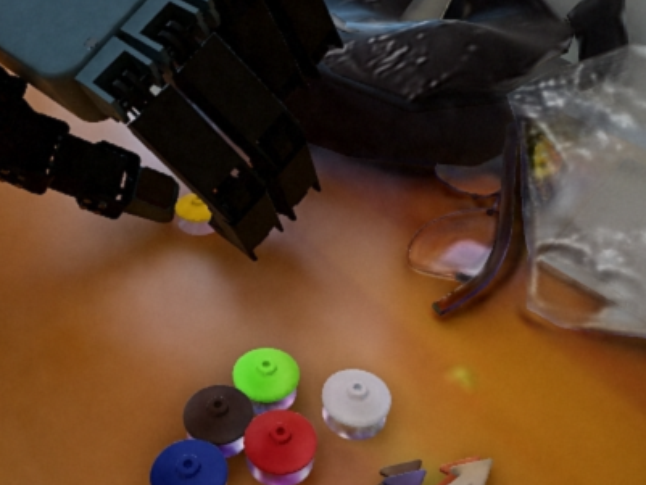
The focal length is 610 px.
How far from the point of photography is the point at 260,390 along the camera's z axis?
8.54 inches

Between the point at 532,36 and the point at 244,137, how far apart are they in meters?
0.227

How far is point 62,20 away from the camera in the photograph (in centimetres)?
22.6

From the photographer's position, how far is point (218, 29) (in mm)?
230

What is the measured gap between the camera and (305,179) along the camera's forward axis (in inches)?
10.56

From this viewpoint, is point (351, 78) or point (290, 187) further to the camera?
point (351, 78)

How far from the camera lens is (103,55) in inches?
8.46

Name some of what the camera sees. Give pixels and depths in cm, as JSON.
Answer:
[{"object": "white arrow stick", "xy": [477, 476], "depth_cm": 20.4}, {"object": "green plastic disc", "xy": [256, 381], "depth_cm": 21.9}, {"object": "blue plastic disc", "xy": [197, 468], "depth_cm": 18.8}]

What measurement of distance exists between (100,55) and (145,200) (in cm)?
9.2

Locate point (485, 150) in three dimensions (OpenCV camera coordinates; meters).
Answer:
(0.093, -0.053, 0.362)

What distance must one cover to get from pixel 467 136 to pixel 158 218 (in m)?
0.175

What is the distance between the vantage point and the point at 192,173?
0.725ft

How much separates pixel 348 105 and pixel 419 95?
4.0 cm

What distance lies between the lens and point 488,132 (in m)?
0.352

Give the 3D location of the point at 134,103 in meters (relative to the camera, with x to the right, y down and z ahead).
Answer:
(-0.067, -0.050, 0.214)

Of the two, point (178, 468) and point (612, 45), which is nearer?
point (178, 468)

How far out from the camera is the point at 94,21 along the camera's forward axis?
22.1 cm

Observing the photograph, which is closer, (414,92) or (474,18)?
(414,92)
